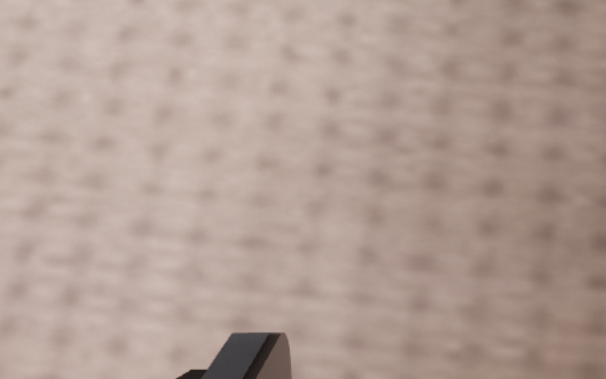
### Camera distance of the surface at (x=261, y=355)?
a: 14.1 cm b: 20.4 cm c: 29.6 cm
a

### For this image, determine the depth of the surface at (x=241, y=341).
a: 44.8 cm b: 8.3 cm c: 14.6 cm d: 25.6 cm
c

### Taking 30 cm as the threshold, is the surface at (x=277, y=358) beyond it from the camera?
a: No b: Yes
a

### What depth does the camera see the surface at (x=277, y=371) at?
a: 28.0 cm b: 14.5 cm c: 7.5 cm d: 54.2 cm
b

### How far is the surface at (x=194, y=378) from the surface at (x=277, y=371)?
1.0 cm

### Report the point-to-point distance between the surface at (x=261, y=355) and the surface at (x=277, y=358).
0.5 cm

